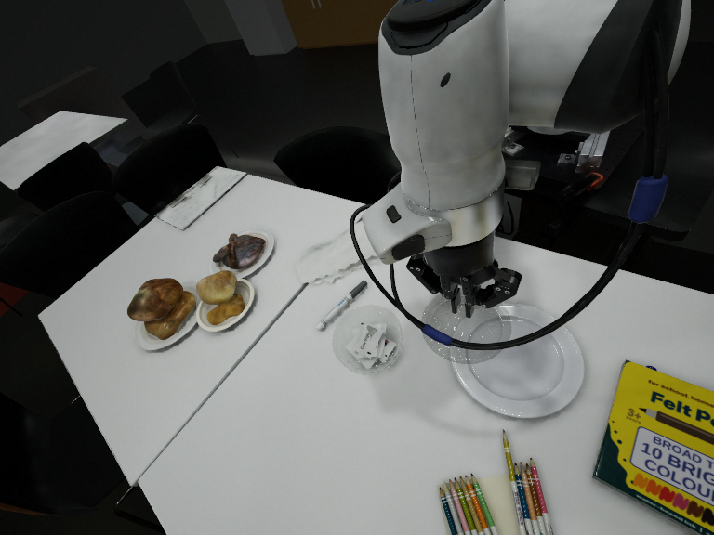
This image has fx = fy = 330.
(1) Tell me the distance from the viewpoint to the white paper at pixel (318, 267).
A. 76.8 centimetres B. 310.8 centimetres C. 195.0 centimetres D. 122.3 centimetres
Solution: A
(2) Depth ordering question: the clear glass bowl at pixel (392, 327) in front of point (436, 192) relative to the camera?
A. No B. Yes
Solution: A
(3) How far do you reckon the clear glass bowl at pixel (392, 327) is from point (218, 212)?
A. 160.1 centimetres B. 75.0 centimetres
Solution: B
